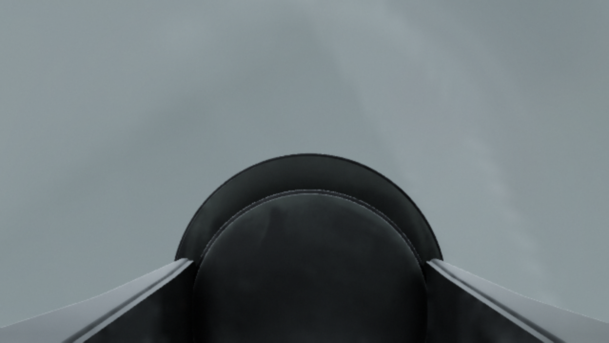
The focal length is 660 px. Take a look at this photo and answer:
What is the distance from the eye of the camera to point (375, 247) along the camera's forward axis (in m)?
0.117

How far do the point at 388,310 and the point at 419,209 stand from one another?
30 millimetres

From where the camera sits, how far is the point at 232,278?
117 millimetres

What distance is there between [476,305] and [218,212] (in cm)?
6.5

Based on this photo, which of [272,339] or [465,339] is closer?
[465,339]

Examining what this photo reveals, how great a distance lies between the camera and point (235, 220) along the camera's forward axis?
0.396 feet

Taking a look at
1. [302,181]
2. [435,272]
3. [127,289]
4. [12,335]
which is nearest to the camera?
[12,335]

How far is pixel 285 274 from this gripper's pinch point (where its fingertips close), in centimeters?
1.3

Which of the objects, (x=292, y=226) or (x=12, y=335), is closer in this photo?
(x=12, y=335)

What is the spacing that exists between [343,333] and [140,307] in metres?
0.042

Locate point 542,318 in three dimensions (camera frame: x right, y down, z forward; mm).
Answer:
(27, 17, 75)

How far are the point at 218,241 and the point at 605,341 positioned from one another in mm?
72

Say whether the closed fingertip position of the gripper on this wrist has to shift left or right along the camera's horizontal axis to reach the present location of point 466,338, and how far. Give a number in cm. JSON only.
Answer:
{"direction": "right", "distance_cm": 2.4}

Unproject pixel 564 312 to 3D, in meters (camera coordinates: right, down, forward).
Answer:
(0.031, 0.017, 0.078)

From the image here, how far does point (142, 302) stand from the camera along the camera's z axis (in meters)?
0.087

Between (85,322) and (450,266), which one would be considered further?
(450,266)

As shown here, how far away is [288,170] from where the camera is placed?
5.45 inches

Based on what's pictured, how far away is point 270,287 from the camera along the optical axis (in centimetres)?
11.5

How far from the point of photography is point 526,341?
0.071 meters

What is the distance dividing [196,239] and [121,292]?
4.9 centimetres

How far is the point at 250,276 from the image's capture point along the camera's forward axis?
0.116 metres

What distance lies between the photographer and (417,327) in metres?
0.119

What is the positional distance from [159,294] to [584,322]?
5.7 centimetres

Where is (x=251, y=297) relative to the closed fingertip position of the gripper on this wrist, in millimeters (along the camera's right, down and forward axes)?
(-9, 2, -12)

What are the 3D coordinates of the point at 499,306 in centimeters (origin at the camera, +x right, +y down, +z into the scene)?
(2.5, 1.7, 8.3)

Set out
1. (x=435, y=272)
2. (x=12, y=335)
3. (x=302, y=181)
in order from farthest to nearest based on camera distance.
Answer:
(x=302, y=181)
(x=435, y=272)
(x=12, y=335)
